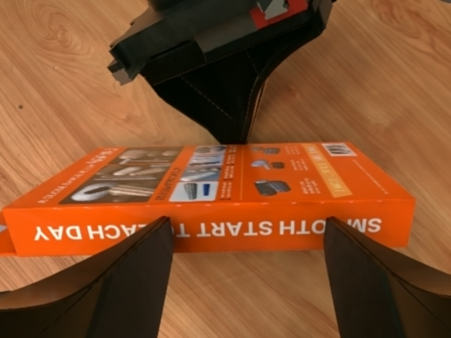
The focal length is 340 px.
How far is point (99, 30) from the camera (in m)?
0.260
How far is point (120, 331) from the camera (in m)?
0.095
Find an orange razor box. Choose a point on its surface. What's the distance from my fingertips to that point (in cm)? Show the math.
Where the fingertips would meet: at (241, 215), depth ≈ 13.9 cm
Orange razor box: at (200, 187), depth ≈ 15.8 cm
Ahead = object depth − fingertip depth = 15.8 − 13.9 = 1.9 cm
Right of the fingertips ≈ -2.0 cm
Down from the fingertips ≈ -1.2 cm
Straight-line distance = √(ahead² + right² + down²) = √(1.9² + (-2.0)² + (-1.2)²) = 3.0 cm
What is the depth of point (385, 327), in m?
0.087
